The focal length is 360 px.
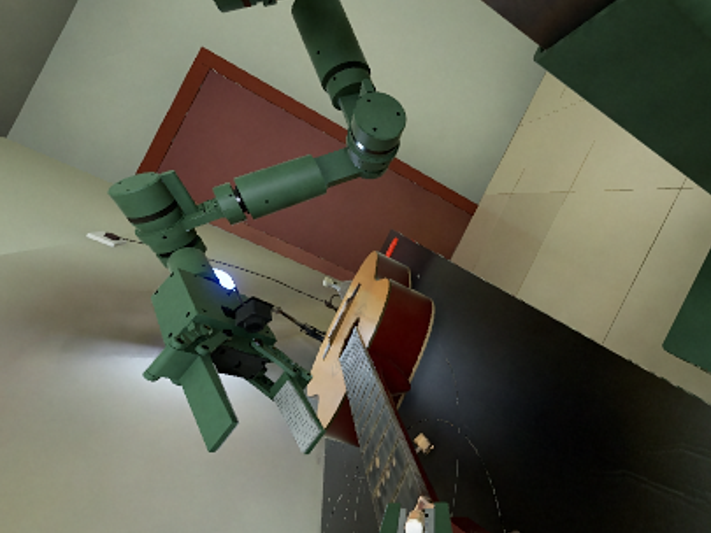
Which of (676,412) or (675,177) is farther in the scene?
(675,177)

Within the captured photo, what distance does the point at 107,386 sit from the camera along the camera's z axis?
829mm

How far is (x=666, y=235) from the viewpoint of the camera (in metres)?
0.92

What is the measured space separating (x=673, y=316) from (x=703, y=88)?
3.132 feet

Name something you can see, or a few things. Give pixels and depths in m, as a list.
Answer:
- acoustic guitar (388, 316): 0.537 m

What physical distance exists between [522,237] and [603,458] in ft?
5.79

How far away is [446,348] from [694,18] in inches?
16.57

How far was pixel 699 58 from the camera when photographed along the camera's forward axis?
0.553ft

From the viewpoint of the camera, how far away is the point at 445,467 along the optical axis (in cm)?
37.4

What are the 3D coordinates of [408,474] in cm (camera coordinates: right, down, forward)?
(4.6, 14.1, 24.9)

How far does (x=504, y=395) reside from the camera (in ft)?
1.06

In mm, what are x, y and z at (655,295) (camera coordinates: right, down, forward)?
(929, 90, 885)

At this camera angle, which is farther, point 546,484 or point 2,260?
point 2,260

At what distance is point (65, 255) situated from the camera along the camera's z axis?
1.32m

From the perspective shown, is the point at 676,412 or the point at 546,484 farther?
the point at 546,484

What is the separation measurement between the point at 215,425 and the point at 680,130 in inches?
16.74

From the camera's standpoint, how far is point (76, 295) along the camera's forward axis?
1112 mm

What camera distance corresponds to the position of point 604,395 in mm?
218
